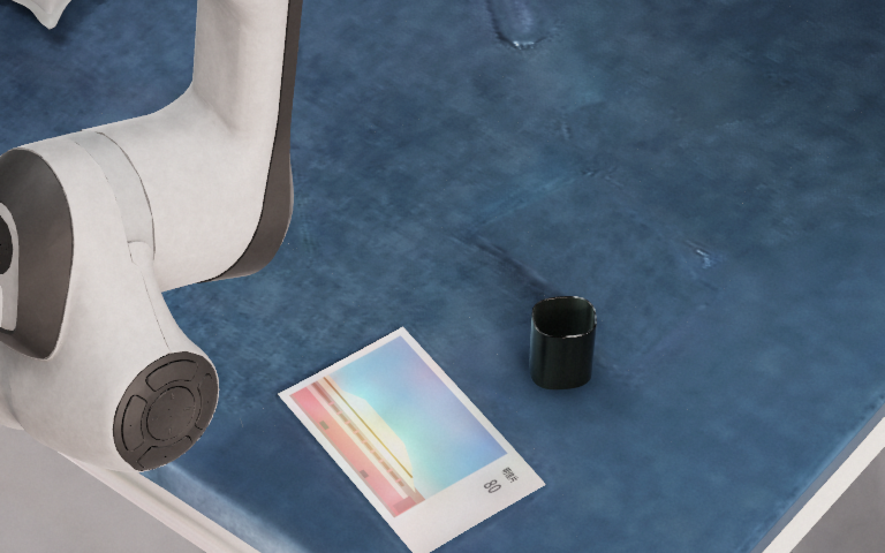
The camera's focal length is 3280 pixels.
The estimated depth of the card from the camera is 1.9 metres.
